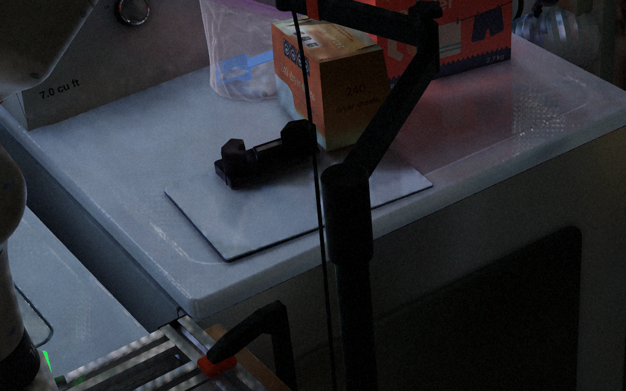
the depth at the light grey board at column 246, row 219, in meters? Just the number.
1.69
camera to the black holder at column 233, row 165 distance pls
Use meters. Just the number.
1.75
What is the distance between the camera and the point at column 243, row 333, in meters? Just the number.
1.41
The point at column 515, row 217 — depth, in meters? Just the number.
1.82
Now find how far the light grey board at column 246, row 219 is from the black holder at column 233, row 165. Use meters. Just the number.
0.09
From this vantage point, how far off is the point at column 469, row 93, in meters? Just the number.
1.93
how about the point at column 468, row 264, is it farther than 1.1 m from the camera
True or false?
true
